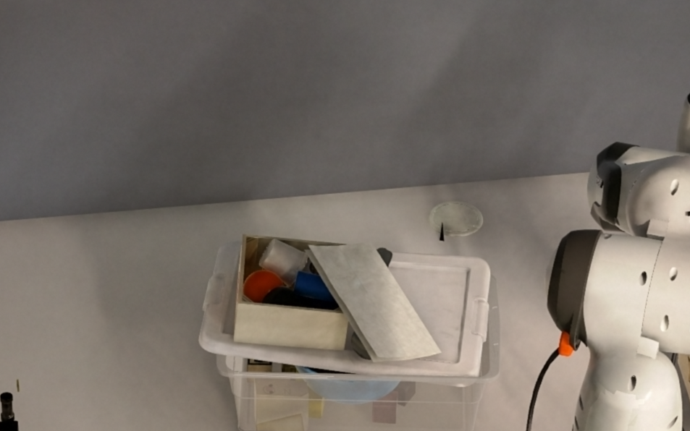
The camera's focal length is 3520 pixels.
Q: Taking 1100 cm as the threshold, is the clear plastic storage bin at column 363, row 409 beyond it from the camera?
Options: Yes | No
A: No
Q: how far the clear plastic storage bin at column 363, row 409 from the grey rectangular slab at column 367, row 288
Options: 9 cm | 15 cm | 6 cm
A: 15 cm
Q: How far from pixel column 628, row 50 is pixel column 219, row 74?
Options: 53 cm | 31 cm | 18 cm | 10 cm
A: 53 cm
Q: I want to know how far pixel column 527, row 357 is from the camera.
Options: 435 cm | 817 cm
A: 435 cm
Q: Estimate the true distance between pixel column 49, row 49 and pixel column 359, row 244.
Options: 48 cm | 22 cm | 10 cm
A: 48 cm
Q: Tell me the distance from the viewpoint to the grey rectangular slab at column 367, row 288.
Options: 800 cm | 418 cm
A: 418 cm
